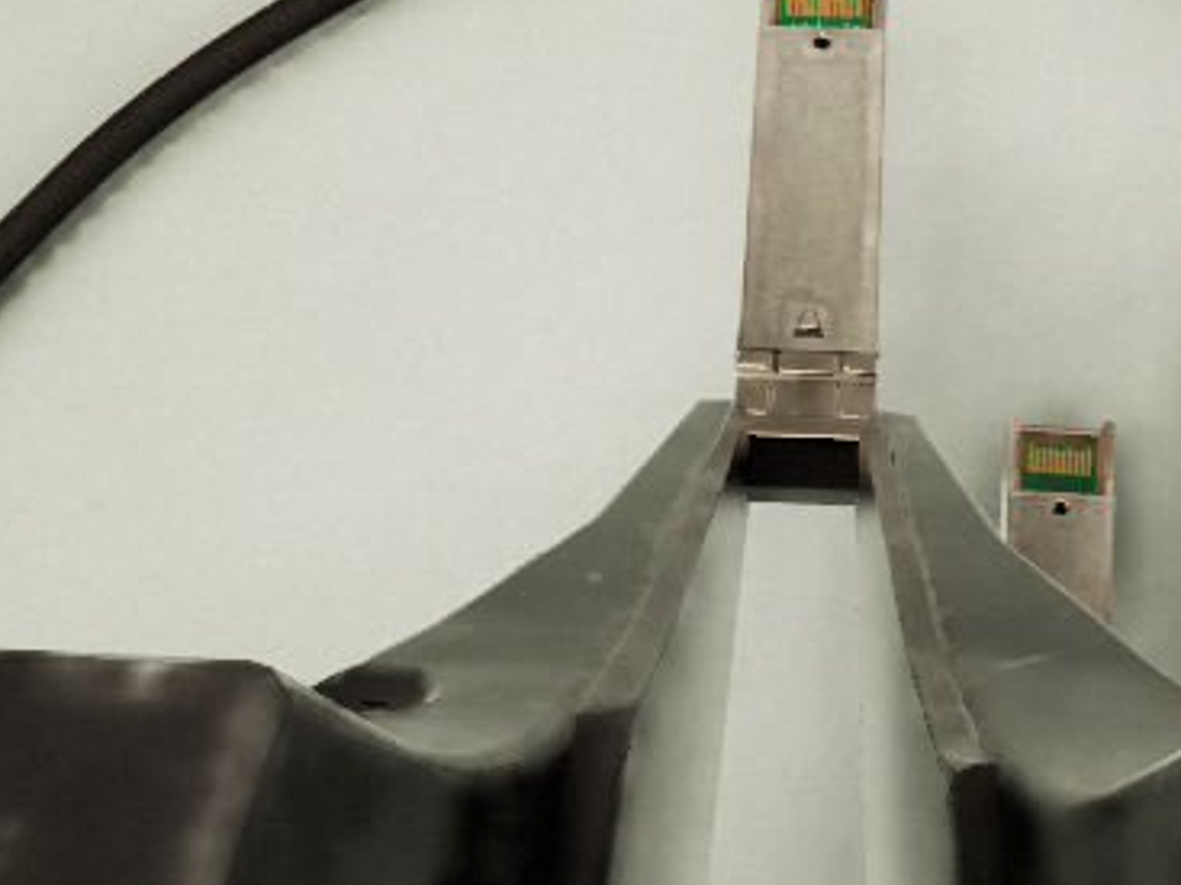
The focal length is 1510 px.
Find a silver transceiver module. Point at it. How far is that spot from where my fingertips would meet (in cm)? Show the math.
Where the fingertips would meet: pixel (805, 399), depth ≈ 14.4 cm
Silver transceiver module: pixel (831, 43), depth ≈ 15.8 cm
Forward = object depth - fingertip depth = 15.8 - 14.4 = 1.4 cm
Right of the fingertips ≈ 0.3 cm
Down from the fingertips ≈ -3.8 cm
Total distance = √(forward² + right² + down²) = √(1.4² + 0.3² + (-3.8)²) = 4.1 cm
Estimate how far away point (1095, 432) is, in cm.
20.0
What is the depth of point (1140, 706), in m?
0.080
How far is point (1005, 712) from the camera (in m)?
0.078
